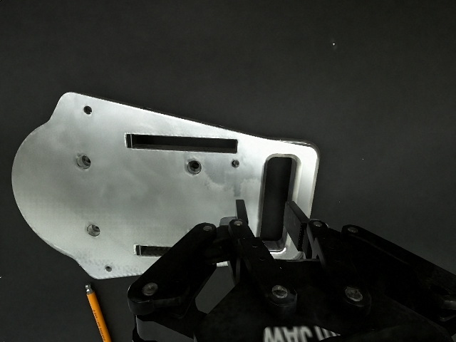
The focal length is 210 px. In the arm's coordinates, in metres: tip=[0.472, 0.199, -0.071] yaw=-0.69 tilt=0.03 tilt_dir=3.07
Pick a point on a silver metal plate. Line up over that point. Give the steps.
Silver metal plate: at (87, 216)
Going straight down, the gripper lands at: (259, 198)
Offset right in the picture ≈ -0.166 m
Offset up in the picture ≈ -0.023 m
Picture right, in the arm's axes = (cos(yaw), sin(yaw)) = (cos(-0.69), sin(-0.69)) = (0.771, -0.637)
Picture up, in the arm's axes = (-sin(yaw), cos(yaw)) = (0.637, 0.771)
Move = offset right · picture right + offset up · picture up = -0.166 · (0.771, -0.637) + (-0.023) · (0.637, 0.771) = (-0.143, 0.088) m
New position = tip + move = (0.472, 0.199) + (-0.143, 0.088) = (0.329, 0.287) m
Length of the move = √((-0.143)² + 0.088²) = 0.168 m
Lined up before moving (within 0.02 m)? 0.168 ≥ 0.02, so no
